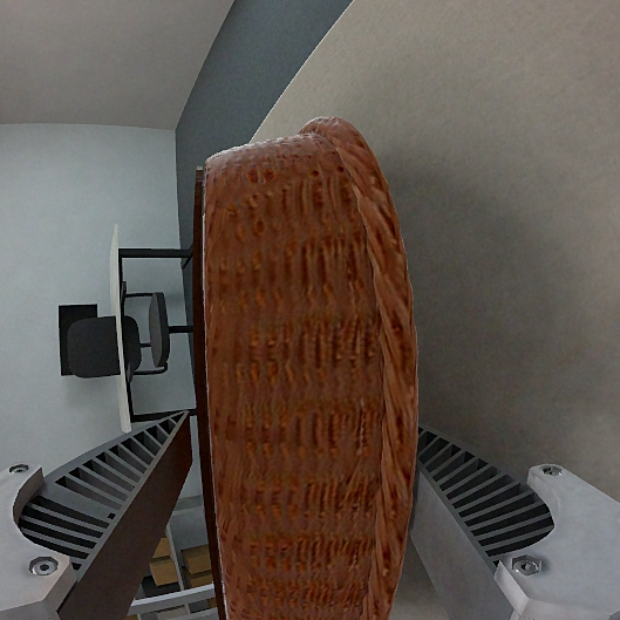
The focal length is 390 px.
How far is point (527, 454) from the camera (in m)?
0.14
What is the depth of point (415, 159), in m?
0.19
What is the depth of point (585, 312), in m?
0.12
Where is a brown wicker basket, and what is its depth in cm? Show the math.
Pixel: (270, 268)
Edge pixels: (195, 390), (418, 384)
Size in pixels = sqrt((418 - 195)^2 + (390 - 384)^2) = 223 px
Actual size: about 7.2 cm
Depth = focal length * actual size / size in pixels = 390 * 7.2 / 223 = 12.6 cm
